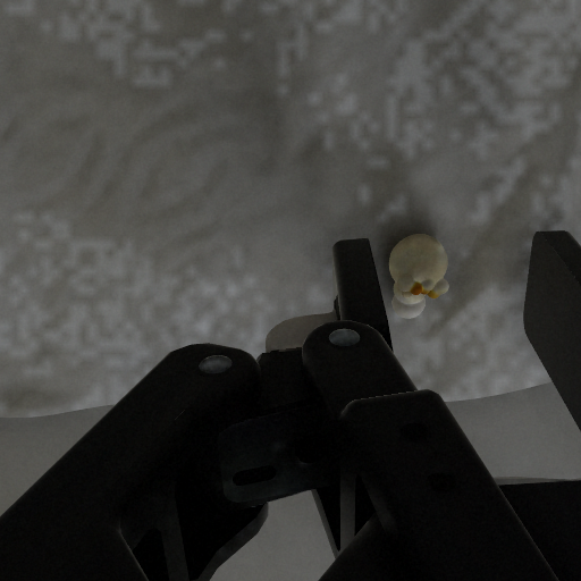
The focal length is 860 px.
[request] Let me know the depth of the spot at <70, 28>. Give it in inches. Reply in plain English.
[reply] In this image, the depth of the spot at <70, 28> is roughly 6.3 inches.
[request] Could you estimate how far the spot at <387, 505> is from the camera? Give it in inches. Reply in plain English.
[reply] In this image, the depth of the spot at <387, 505> is roughly 3.4 inches.
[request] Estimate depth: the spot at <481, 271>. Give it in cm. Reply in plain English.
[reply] Seen from the camera, the spot at <481, 271> lies at a depth of 18.4 centimeters.
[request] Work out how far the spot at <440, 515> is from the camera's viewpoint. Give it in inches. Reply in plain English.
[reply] The distance between the lens and the spot at <440, 515> is 3.2 inches.
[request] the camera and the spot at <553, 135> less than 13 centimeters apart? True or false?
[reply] false
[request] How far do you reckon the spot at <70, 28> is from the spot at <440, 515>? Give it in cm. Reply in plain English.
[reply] The direct distance between the spot at <70, 28> and the spot at <440, 515> works out to 11.9 centimeters.
